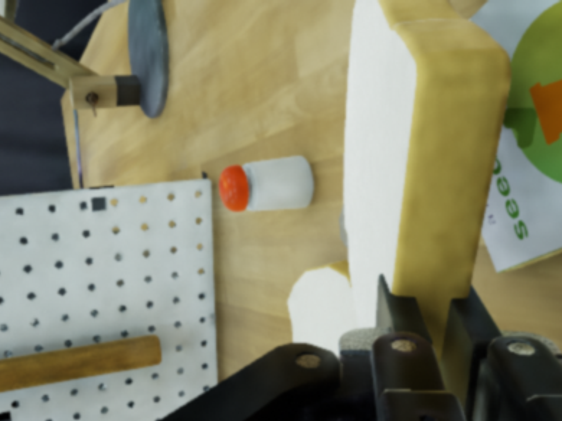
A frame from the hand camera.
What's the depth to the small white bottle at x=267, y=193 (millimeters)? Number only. 402
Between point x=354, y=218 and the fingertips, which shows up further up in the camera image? point x=354, y=218
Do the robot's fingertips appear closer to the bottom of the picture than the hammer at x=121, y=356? no
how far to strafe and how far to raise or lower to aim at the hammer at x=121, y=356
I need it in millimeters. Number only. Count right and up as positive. (-191, -215)
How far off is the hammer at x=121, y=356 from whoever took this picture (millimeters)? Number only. 569
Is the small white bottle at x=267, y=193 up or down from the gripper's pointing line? down
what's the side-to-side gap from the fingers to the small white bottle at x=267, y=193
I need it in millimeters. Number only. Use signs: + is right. -55
